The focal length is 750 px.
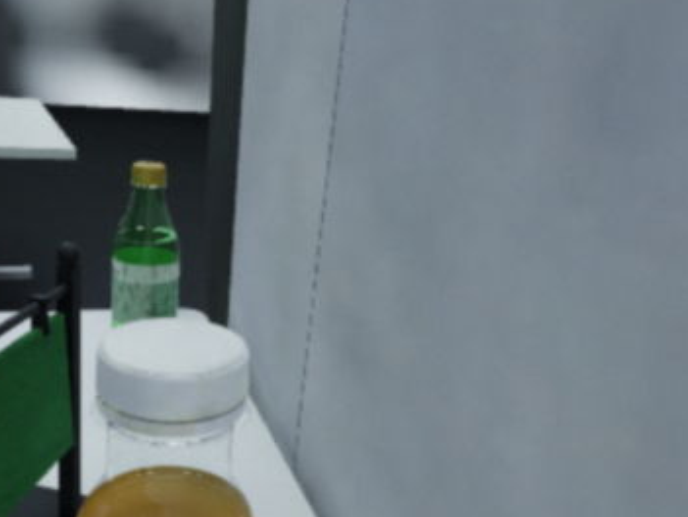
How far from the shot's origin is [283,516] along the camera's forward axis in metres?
0.597

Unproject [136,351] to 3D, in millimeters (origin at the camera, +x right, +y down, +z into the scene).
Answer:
(-51, 23, 180)

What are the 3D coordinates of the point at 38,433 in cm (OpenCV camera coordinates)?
(-19.3, 11.1, 45.4)

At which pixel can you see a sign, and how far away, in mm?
(26, 398), 437 mm

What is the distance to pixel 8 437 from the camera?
16.53 inches

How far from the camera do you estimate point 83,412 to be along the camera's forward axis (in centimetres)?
71.2

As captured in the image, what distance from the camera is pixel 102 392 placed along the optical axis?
17.7 centimetres

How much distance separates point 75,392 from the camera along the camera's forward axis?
0.507 m

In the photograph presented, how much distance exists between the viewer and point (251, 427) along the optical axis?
0.726 m

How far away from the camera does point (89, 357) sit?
830mm

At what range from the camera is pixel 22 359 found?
1.411 ft

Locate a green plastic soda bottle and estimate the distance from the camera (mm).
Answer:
(159, 247), 668 mm

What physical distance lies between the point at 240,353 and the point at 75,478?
0.404 m
